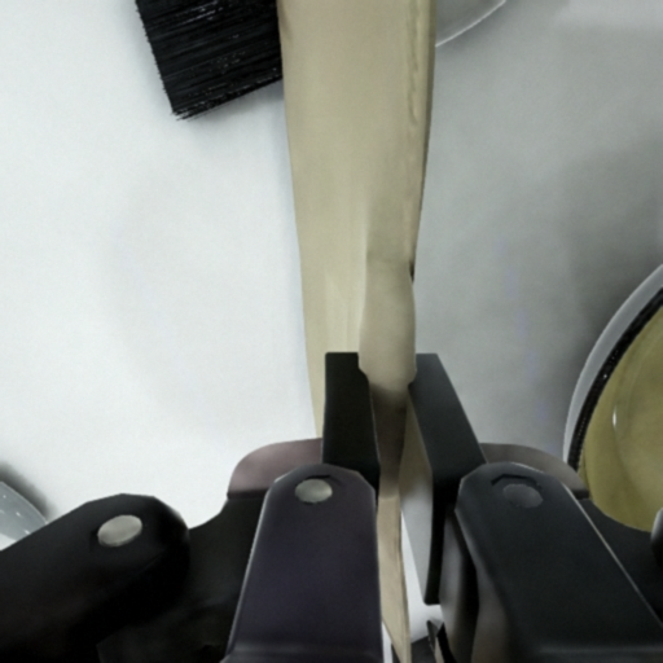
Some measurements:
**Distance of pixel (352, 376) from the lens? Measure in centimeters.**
around 8.7 centimeters

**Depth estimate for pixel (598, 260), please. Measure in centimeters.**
around 22.0 centimeters

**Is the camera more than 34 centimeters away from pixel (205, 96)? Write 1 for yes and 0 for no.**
0

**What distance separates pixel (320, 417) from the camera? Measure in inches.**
around 8.2 inches

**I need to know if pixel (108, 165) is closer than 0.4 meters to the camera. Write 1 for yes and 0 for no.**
1

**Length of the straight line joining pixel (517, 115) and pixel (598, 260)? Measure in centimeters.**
around 6.8 centimeters

